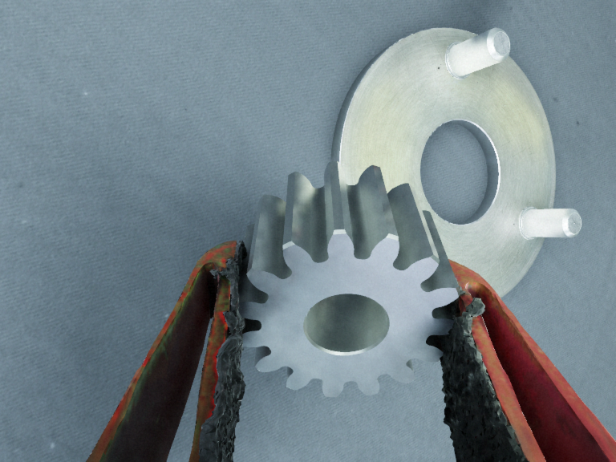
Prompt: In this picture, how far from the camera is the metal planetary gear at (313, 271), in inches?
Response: I'd estimate 3.2 inches.

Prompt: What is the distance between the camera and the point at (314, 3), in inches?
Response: Somewhere near 8.2 inches.

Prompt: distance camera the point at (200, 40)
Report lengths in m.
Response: About 0.186 metres.

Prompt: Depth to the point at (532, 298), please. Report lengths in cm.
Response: Estimated at 27.2 centimetres.

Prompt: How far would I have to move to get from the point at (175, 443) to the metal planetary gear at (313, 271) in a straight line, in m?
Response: approx 0.136 metres

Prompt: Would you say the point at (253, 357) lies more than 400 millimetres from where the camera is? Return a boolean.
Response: false

